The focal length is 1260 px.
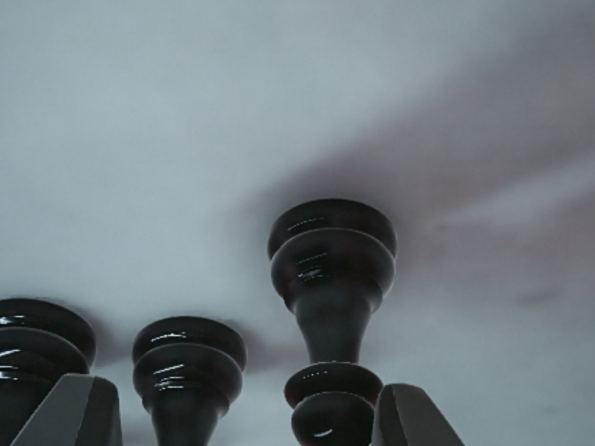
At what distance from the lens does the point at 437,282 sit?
0.124 meters

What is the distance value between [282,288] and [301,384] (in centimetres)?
1.2

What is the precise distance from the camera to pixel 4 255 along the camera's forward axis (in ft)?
0.399

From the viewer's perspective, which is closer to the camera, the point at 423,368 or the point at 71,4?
the point at 71,4

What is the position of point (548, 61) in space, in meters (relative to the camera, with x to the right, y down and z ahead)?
(0.020, -0.013, 0.101)

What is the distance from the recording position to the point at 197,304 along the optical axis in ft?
0.418

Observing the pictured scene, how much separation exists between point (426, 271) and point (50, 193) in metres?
0.037

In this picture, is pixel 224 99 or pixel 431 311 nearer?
pixel 224 99

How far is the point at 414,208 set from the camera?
0.115 metres

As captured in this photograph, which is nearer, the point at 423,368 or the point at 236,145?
the point at 236,145

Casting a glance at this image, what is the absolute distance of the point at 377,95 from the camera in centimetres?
10.4

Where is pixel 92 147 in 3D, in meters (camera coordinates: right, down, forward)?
(-0.018, -0.007, 0.109)

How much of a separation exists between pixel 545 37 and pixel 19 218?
5.1cm

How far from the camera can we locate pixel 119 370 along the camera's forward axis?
13.7 cm

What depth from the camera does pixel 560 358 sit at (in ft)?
0.440

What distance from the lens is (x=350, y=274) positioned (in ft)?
0.363

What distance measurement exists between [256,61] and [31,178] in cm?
2.5
